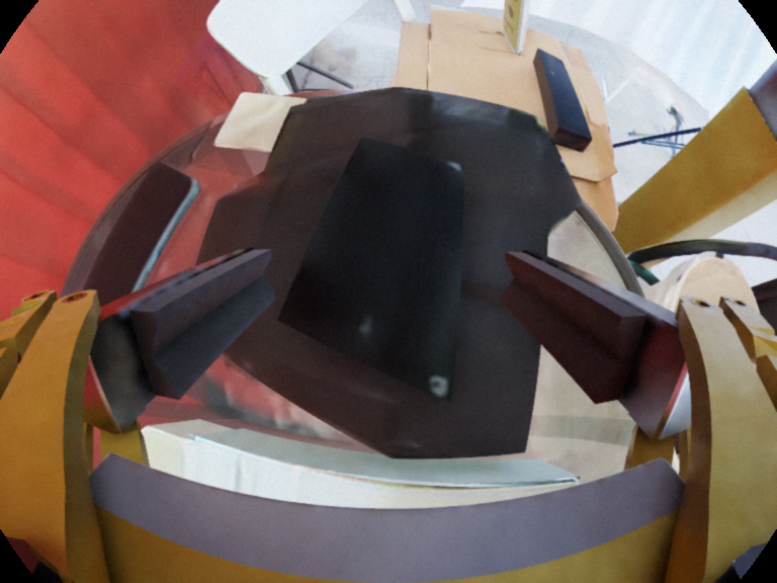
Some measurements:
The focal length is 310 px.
(1) Straight-line distance, gripper fingertips to the small flat cream square, in centimeters? Digits only.
Solution: 20.0
(2) Is the TCP nearer pixel (307, 277) or pixel (173, 225)?
Solution: pixel (307, 277)
(3) Find the gripper displacement, left-right and up-down in the camera view, that aligns it with pixel (431, 255). [centimeters] Digits only. Use signs: + is right and down.
Solution: [1.9, -0.3]
(4) What's the approach-axis offset to pixel (431, 255) from the fingertips, in centimeters? Digits only.
Solution: 0.8
